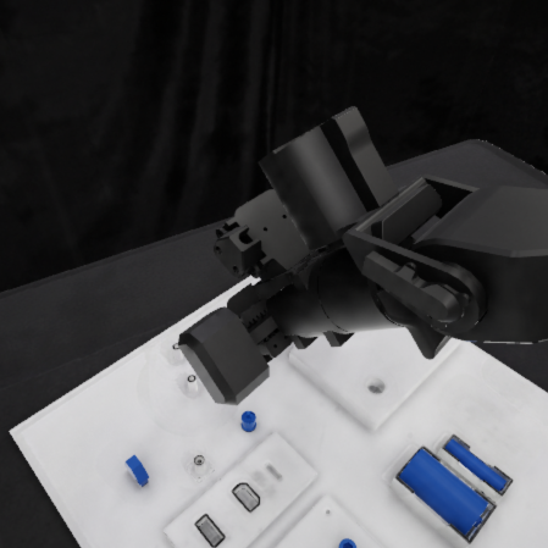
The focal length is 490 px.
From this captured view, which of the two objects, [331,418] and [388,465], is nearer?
[388,465]

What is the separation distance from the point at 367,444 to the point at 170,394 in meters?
0.183

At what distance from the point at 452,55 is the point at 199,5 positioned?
2.788 ft

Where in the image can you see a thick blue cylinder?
(463, 509)

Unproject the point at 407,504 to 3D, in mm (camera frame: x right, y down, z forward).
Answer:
(105, 182, 384)

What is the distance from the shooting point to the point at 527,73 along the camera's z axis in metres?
1.547

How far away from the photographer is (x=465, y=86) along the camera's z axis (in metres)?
1.680

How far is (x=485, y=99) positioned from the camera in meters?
1.702

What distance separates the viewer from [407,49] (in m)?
1.587

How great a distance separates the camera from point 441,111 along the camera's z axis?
173.7 centimetres

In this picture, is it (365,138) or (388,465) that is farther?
(388,465)

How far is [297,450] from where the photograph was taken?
0.413 metres

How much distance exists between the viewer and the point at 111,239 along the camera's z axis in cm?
154.9

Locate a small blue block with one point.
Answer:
(140, 476)

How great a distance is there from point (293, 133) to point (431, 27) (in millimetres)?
530

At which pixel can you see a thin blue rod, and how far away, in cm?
(482, 472), 39.1 cm

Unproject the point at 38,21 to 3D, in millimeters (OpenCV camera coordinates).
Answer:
(-502, -538, 1041)

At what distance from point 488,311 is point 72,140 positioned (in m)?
1.291

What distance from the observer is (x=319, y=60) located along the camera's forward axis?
153.1 cm

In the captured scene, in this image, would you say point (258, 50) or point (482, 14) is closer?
point (258, 50)
